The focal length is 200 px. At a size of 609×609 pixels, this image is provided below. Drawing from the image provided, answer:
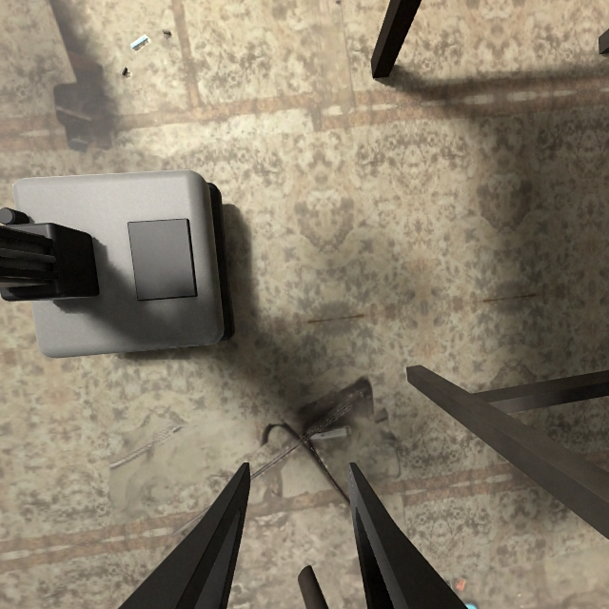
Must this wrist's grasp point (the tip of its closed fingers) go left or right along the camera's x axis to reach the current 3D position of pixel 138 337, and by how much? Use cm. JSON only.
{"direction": "left", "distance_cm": 43.1}

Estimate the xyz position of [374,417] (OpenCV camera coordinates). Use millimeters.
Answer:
(270, 436, 767)

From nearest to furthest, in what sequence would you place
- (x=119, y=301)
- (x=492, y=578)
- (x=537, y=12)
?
(x=119, y=301), (x=537, y=12), (x=492, y=578)

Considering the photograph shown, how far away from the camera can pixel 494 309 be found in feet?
2.508

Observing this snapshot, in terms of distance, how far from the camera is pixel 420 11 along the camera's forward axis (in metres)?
0.688

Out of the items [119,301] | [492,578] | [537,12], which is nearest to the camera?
[119,301]

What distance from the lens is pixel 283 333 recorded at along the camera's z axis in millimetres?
731

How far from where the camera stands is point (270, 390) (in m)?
0.741

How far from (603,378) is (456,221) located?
1.974 feet

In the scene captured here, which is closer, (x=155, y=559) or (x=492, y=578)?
(x=155, y=559)

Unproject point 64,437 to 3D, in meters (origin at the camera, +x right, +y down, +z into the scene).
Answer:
(-0.866, 0.479, 0.715)

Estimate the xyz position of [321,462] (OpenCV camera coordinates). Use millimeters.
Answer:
(64, 604, 756)

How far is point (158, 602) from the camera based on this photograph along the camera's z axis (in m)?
0.046

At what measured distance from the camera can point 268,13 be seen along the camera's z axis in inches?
26.21

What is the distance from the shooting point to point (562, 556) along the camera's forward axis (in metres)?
0.843

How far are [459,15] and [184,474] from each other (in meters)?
1.927

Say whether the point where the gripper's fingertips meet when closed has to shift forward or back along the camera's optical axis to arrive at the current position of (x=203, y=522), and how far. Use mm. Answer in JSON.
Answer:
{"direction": "back", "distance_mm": 34}

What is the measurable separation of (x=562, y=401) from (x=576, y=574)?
1082mm

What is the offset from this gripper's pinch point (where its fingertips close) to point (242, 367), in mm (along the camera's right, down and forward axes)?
(-227, 150, 632)

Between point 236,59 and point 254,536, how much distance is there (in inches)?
68.19

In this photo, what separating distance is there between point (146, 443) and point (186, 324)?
57.6cm

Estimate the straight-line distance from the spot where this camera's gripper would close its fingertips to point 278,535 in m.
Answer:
1.068

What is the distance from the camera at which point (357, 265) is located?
729 mm

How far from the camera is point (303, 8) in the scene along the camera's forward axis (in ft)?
2.197

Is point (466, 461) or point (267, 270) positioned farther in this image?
point (466, 461)

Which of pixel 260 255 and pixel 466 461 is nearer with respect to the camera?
pixel 260 255

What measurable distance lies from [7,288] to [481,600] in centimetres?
192.7
